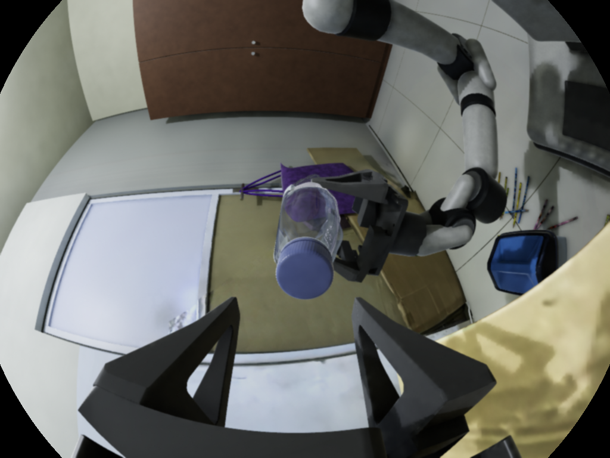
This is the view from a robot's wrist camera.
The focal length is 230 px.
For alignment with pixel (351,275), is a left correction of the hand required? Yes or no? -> No.
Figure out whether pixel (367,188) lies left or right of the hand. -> Right.
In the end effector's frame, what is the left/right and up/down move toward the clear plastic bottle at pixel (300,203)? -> Right: 0.003 m / up: 0.037 m.
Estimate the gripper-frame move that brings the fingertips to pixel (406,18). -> Right: 0.159 m / up: 0.279 m / forward: 0.221 m.
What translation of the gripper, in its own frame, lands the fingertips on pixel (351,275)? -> Right: 0.063 m / down: 0.074 m / forward: 0.132 m.
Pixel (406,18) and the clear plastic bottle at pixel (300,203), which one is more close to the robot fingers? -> The clear plastic bottle at pixel (300,203).
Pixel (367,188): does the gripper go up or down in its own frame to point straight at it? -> Up.
